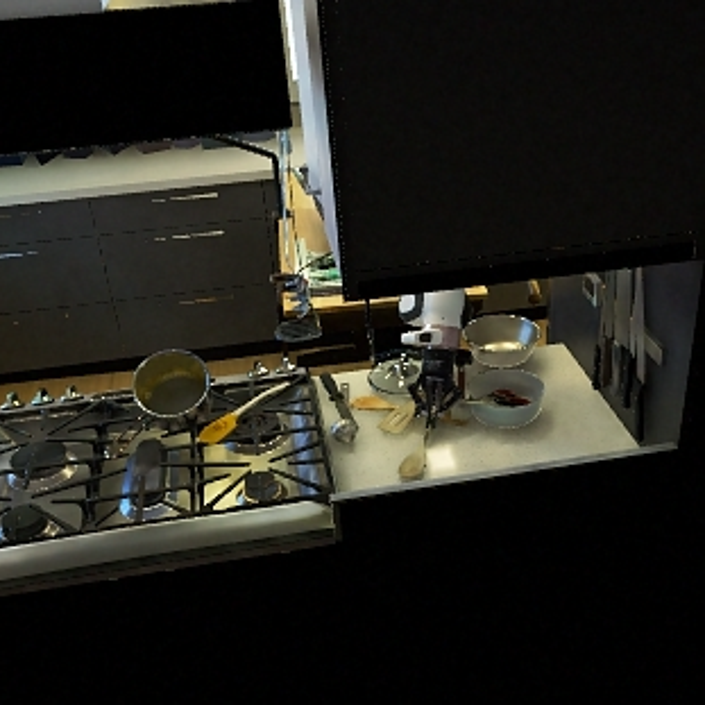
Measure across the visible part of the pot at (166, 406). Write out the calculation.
Real size: about 14.7 cm
Edge pixels: (138, 369), (163, 430)
Size in pixels = sqrt((163 - 138)^2 + (430 - 369)^2) = 66 px
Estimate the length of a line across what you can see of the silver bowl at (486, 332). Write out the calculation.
Real size: about 17.7 cm
Edge pixels: (467, 341), (536, 341)
Size in pixels = 536 - 467 = 69 px
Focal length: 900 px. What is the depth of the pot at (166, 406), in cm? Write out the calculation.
Distance from the camera = focal length * real size / size in pixels = 900 * 14.7 / 66 = 200.5 cm
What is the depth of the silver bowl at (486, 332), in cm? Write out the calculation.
Distance from the camera = focal length * real size / size in pixels = 900 * 17.7 / 69 = 230.9 cm
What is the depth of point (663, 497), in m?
1.82
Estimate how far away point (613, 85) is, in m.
1.36
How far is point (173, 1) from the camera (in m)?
1.23
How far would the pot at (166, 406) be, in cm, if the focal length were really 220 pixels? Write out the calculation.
Distance from the camera = focal length * real size / size in pixels = 220 * 14.7 / 66 = 49.0 cm
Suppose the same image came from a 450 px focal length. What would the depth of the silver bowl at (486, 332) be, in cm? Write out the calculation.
Distance from the camera = focal length * real size / size in pixels = 450 * 17.7 / 69 = 115.4 cm
